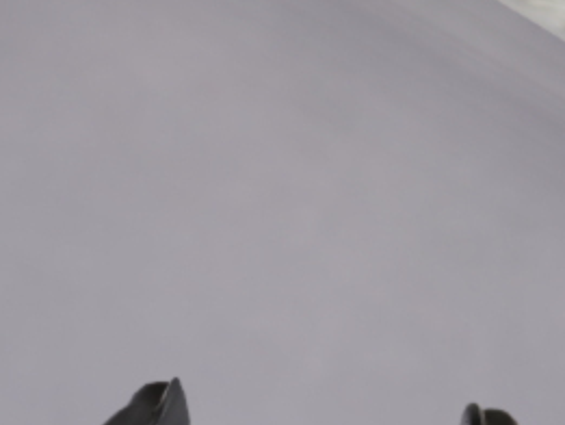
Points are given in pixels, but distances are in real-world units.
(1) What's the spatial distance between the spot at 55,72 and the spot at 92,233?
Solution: 0.069 metres
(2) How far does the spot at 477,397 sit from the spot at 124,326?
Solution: 0.182 metres
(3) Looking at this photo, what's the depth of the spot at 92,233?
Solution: 0.495 metres
